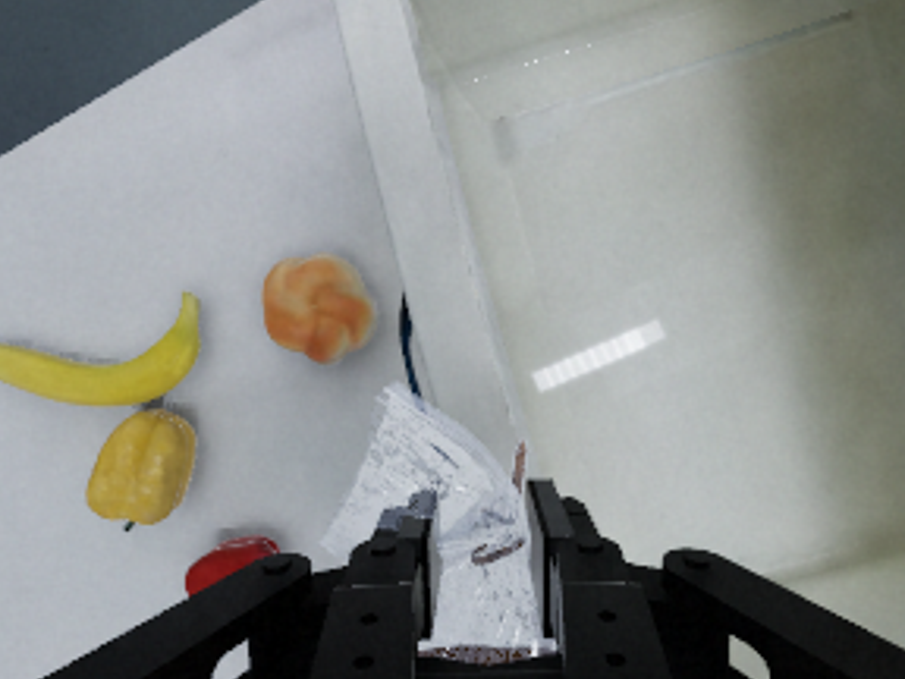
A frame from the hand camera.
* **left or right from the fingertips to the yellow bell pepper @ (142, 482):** left
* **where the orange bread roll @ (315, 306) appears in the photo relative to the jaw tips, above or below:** above
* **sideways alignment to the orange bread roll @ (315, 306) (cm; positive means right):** -13.5
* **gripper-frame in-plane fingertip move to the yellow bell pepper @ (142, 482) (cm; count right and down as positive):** (-27.1, 10.1)
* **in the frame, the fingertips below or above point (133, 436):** below
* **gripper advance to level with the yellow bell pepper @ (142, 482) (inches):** 12.0
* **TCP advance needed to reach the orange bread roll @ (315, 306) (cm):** 33.5
